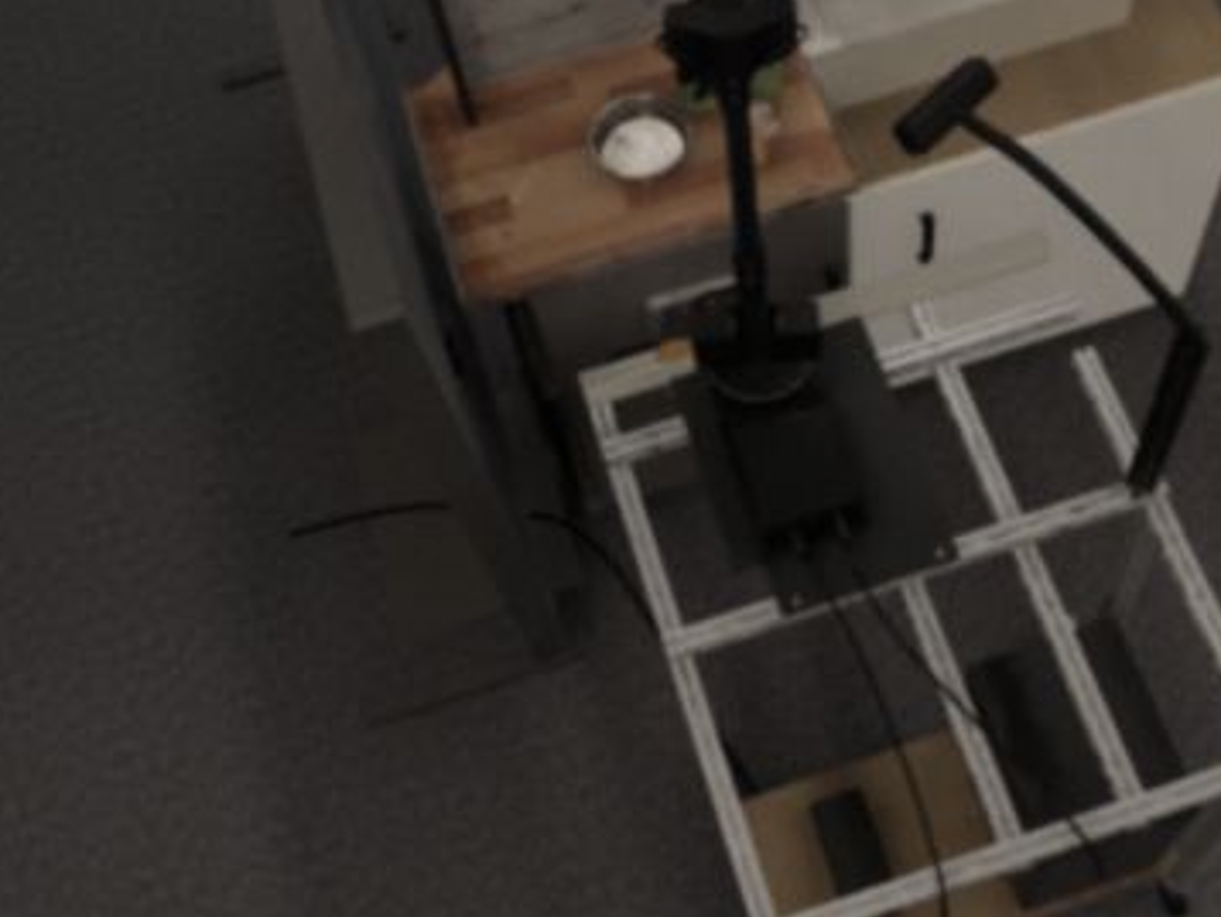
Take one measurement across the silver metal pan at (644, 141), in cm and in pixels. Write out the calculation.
Actual size ≈ 9.8 cm
Opposite edges: (592, 151), (690, 132)
Size in pixels = sqrt((690 - 592)^2 + (151 - 132)^2) = 100 px
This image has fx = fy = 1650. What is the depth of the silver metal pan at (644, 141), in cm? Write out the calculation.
Depth = focal length * actual size / size in pixels = 1650 * 9.8 / 100 = 161.7 cm
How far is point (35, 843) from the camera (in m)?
1.959
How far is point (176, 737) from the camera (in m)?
2.007
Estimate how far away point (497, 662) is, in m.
2.009
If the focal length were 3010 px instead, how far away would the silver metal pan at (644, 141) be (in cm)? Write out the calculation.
Depth = focal length * actual size / size in pixels = 3010 * 9.8 / 100 = 295.0 cm
